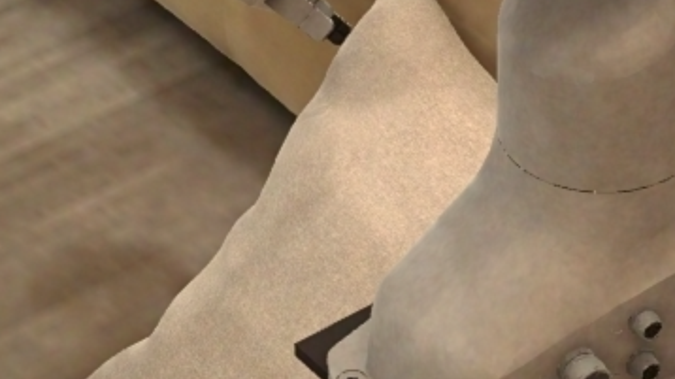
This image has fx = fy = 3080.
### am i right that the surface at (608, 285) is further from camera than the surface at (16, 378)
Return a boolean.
false

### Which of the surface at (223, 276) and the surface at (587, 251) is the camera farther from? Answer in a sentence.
Of the pair the surface at (223, 276) and the surface at (587, 251), the one farther out is the surface at (223, 276).

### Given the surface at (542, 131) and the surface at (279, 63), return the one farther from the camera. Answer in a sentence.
Looking at the surface at (542, 131) and the surface at (279, 63), the one further back is the surface at (279, 63).

